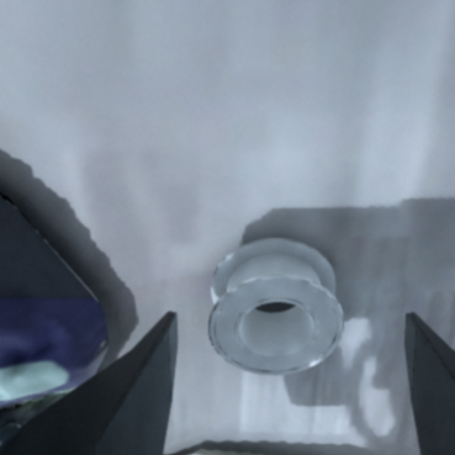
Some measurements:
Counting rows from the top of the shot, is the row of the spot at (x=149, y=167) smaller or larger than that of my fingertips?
smaller
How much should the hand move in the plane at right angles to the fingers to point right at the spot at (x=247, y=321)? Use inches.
left by 0.6, up by 0.0
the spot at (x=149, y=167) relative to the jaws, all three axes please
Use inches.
left by 1.8, up by 2.3, forward by 0.4
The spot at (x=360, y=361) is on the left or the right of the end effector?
right
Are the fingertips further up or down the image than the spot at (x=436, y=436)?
up
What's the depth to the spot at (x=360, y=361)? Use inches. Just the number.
8.9
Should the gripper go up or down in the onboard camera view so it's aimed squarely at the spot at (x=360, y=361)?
down
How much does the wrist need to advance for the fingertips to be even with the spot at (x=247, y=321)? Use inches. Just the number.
0.8
